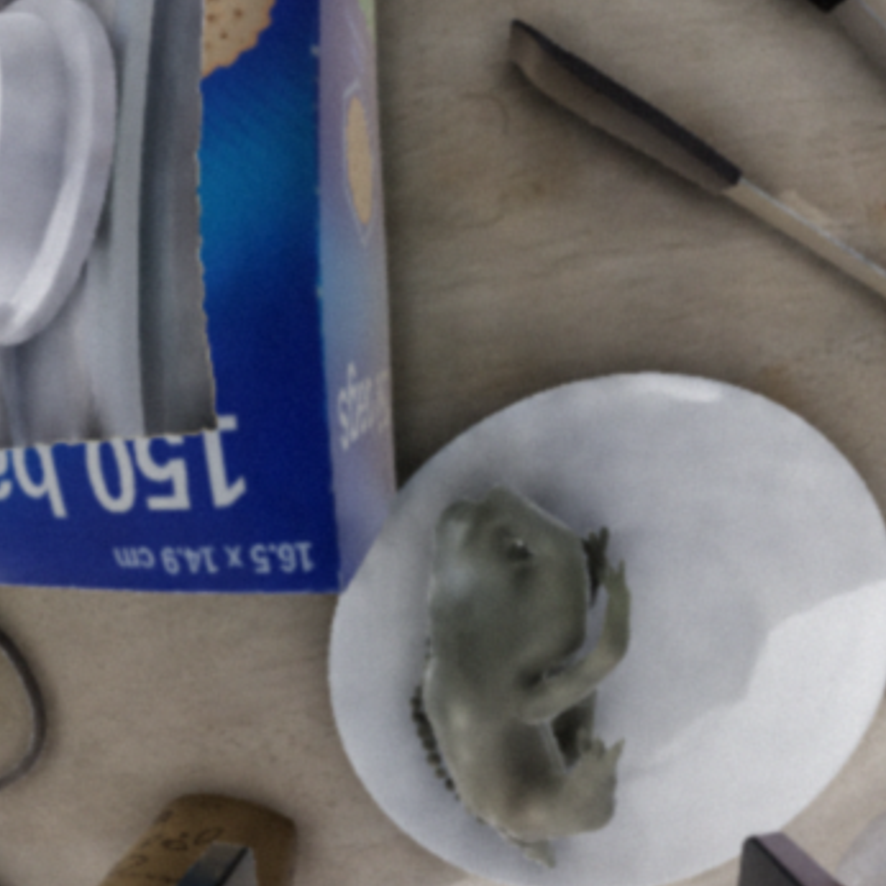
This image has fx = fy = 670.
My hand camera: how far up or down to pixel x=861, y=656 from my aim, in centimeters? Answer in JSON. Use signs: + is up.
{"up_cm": 2.0}
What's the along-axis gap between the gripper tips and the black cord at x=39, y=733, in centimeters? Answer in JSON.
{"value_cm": 10.8}
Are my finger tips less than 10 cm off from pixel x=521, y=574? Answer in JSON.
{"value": true}
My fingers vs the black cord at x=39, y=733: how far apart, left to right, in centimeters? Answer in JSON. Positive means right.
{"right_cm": -17.6}
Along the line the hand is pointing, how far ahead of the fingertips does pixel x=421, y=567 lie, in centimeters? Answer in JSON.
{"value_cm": 7.2}
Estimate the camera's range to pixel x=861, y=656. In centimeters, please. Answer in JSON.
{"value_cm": 18.7}
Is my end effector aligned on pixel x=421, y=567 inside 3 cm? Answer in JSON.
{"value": false}
